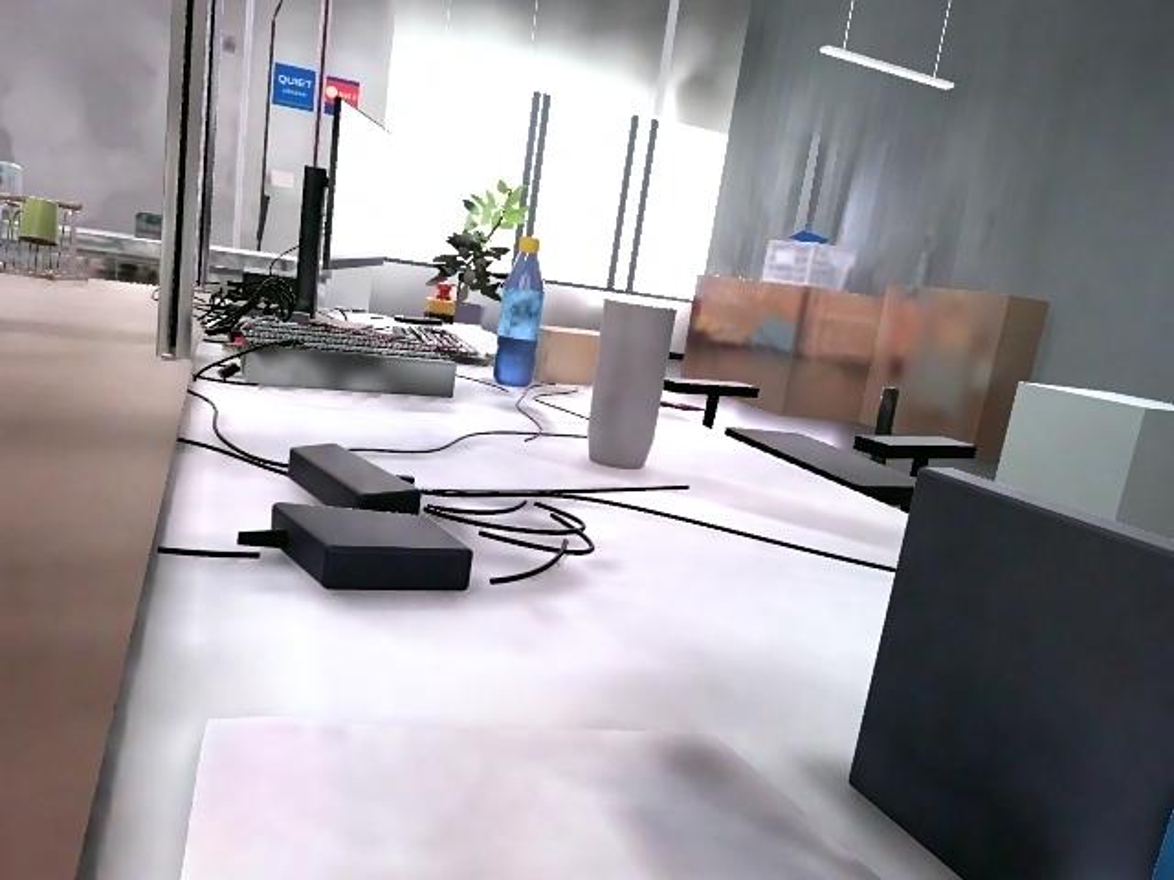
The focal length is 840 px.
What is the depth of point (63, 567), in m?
0.43
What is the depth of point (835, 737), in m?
0.39
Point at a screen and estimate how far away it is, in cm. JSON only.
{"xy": [358, 184], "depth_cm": 175.5}
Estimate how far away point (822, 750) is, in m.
0.38
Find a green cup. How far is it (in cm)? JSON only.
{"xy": [33, 228], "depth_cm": 180.0}
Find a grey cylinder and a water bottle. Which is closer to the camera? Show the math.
Grey cylinder: at (631, 325), depth ≈ 84.0 cm
Water bottle: at (514, 323), depth ≈ 132.0 cm
Comparison: 84.0 < 132.0
Answer: grey cylinder
